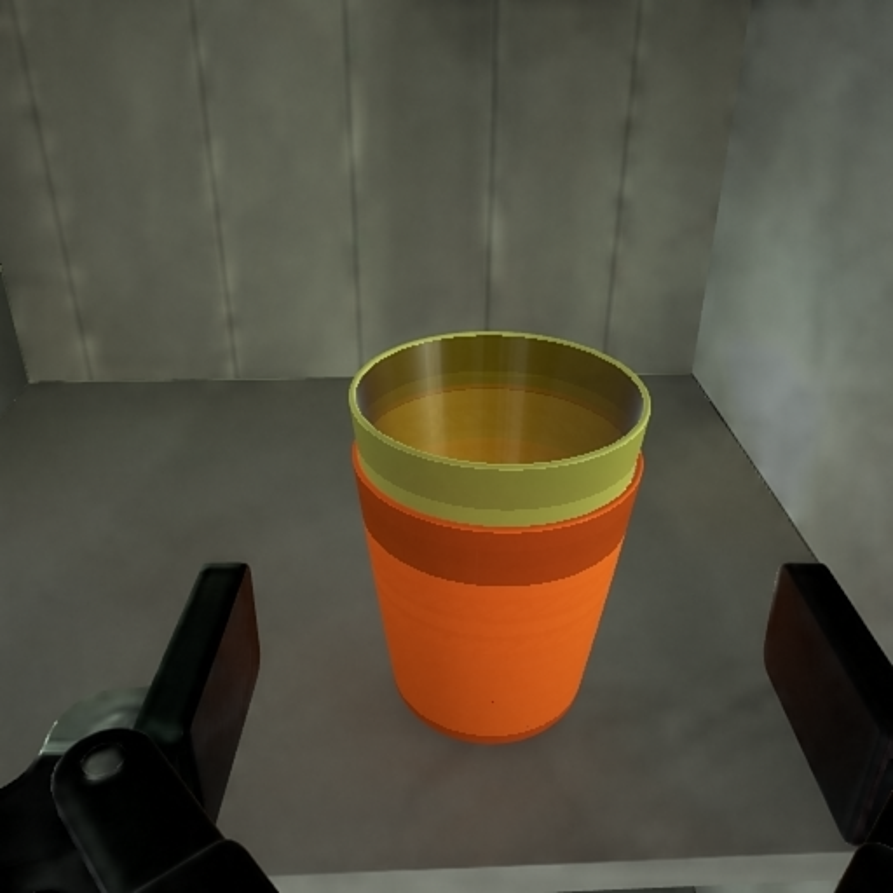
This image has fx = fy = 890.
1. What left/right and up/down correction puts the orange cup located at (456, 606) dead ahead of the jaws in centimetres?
left 0.8 and down 4.5
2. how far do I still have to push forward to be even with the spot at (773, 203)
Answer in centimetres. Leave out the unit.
24.3
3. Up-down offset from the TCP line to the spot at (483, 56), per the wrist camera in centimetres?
up 6.2
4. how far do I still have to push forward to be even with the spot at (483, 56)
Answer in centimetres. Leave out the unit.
29.7
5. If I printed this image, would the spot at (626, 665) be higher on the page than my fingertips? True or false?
False
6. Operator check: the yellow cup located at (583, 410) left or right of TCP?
right
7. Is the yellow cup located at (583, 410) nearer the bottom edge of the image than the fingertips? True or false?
False
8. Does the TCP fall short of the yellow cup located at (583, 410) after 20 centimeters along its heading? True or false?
False
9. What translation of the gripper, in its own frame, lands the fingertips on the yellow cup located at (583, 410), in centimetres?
right 2.9, down 1.7 and forward 10.1
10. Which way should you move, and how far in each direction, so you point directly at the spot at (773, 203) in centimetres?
right 12.5 and up 1.0
